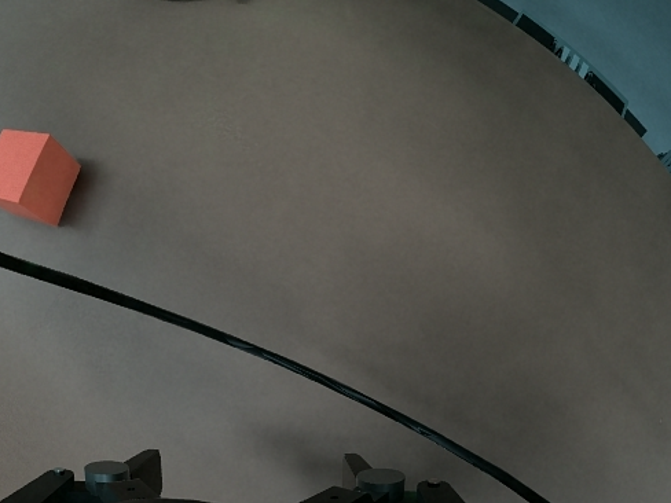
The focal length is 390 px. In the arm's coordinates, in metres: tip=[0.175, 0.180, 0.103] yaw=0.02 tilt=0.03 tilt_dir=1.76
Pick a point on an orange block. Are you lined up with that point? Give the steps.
Orange block: pixel (19, 184)
Where the gripper would land: (263, 431)
Gap right in the picture ≈ -0.188 m
Gap up in the picture ≈ 0.180 m
Picture right, in the arm's axes = (cos(yaw), sin(yaw)) = (cos(0.02), sin(0.02)) = (1.000, 0.020)
Picture up, in the arm's axes = (-sin(yaw), cos(yaw)) = (-0.020, 1.000)
Move = gap right × picture right + gap up × picture up = -0.188 × (1.000, 0.020) + 0.180 × (-0.020, 1.000) = (-0.192, 0.176) m
Goal = tip + move = (0.175, 0.180) + (-0.192, 0.176) = (-0.017, 0.356) m
Length of the move = √((-0.192)² + 0.176²) = 0.260 m
Lined up (within 0.02 m)? 0.260 ≥ 0.02, so no
